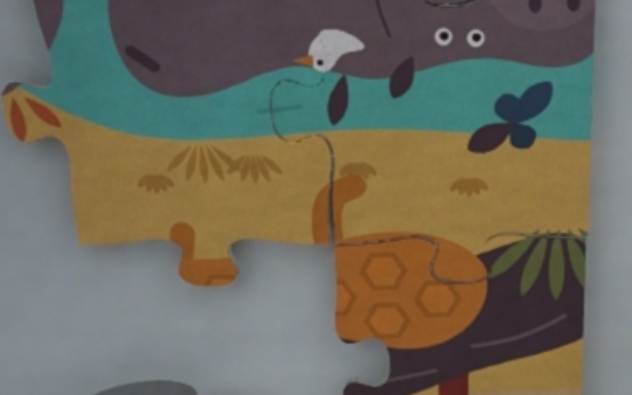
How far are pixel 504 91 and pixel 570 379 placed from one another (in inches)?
2.66

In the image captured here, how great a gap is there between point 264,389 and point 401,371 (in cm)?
3.2

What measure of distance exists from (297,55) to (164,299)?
0.209 ft

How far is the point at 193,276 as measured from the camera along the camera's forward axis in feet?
0.63

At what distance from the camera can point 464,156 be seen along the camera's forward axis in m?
0.17

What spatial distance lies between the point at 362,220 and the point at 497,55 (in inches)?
1.71

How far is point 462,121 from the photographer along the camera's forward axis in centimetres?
16.9

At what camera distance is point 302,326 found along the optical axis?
19.6cm

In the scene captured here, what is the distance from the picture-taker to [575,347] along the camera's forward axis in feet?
0.61

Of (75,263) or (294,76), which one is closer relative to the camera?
(294,76)

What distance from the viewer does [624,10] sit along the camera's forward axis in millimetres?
159

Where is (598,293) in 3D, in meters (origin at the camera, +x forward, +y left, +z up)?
(0.183, -0.060, -0.020)

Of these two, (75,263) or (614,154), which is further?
(75,263)

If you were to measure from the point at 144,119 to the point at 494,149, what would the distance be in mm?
68

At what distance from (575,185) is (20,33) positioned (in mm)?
110

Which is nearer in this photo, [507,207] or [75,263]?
[507,207]

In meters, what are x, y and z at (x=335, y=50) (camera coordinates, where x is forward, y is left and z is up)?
(0.167, -0.004, 0.027)

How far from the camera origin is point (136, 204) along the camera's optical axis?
0.609 ft

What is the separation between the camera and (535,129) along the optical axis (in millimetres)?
168

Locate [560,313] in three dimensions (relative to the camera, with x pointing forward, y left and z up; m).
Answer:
(0.183, -0.052, -0.025)

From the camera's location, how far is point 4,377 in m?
0.21
